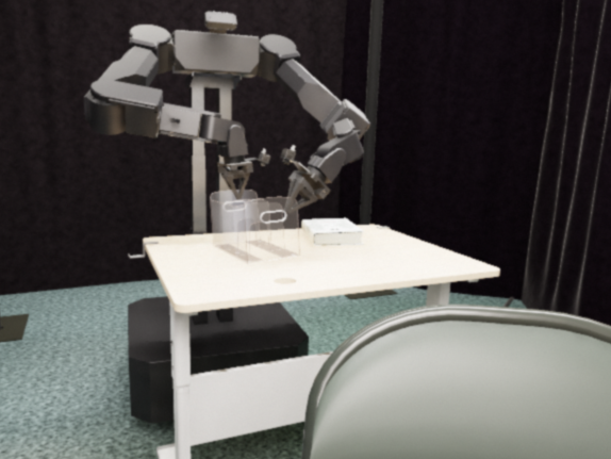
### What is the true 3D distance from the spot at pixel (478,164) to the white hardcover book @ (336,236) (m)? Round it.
They're about 1.7m apart.

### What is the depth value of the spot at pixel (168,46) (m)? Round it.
Close to 1.5m.

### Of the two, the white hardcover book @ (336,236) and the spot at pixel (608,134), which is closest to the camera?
the white hardcover book @ (336,236)

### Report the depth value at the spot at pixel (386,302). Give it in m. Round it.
2.9m from the camera.

